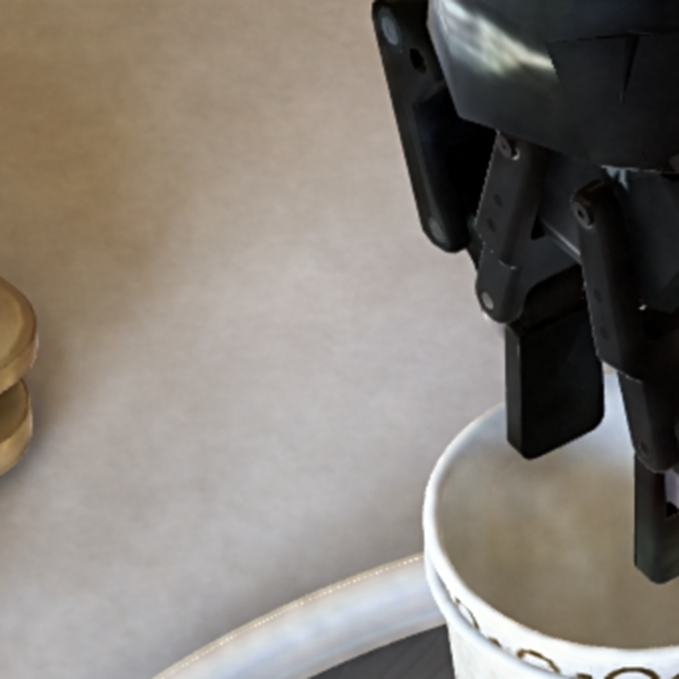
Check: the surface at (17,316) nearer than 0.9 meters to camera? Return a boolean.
False
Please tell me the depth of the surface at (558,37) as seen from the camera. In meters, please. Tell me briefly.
1.10 meters from the camera.
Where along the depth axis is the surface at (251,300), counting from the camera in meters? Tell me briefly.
Somewhere near 1.50 meters.
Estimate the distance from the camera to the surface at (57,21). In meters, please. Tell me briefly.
I'd say 1.59 meters.
